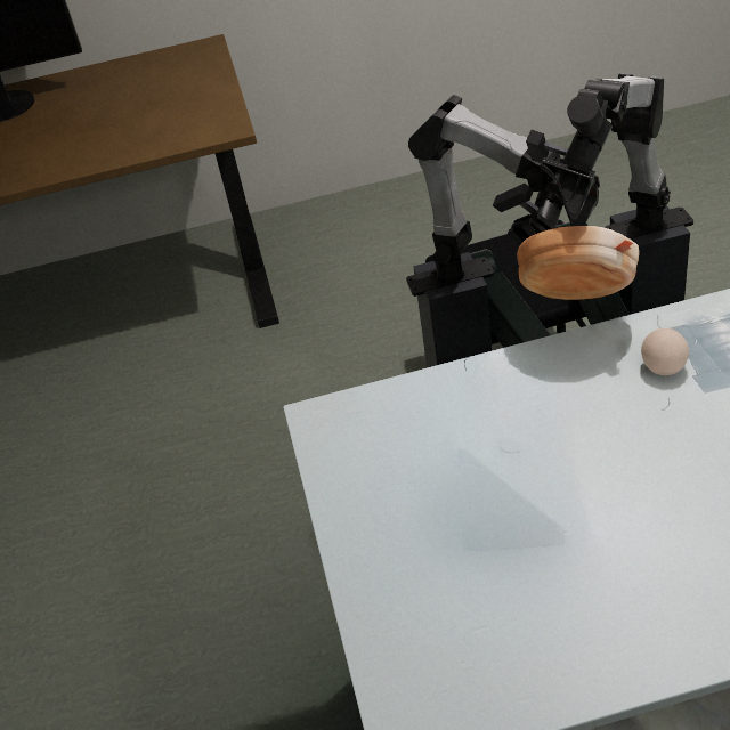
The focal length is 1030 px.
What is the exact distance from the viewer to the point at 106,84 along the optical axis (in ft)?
10.944

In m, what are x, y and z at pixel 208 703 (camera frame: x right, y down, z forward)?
(-0.373, 0.803, 2.437)

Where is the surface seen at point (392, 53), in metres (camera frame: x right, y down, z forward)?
(0.101, -1.128, 3.711)

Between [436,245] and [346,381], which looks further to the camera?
[346,381]

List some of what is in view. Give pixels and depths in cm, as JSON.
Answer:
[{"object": "round orange dish", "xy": [546, 265], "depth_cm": 190.6}, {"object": "pale pinkish sphere", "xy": [662, 361], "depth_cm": 189.5}]

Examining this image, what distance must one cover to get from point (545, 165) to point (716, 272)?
1688 millimetres

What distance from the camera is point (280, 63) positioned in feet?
11.938

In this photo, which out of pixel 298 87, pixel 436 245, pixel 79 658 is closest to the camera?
pixel 436 245

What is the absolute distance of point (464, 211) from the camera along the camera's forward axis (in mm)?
3804

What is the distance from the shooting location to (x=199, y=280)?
3718mm

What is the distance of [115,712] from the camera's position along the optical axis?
8.050 feet

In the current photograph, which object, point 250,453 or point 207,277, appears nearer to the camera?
point 250,453

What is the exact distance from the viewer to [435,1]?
362.4cm

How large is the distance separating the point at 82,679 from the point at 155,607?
249mm

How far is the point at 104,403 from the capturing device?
3290mm

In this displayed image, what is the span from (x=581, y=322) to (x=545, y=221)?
96.7 cm

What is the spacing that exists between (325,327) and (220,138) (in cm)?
75.4

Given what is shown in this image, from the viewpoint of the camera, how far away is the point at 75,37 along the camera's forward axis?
3192mm
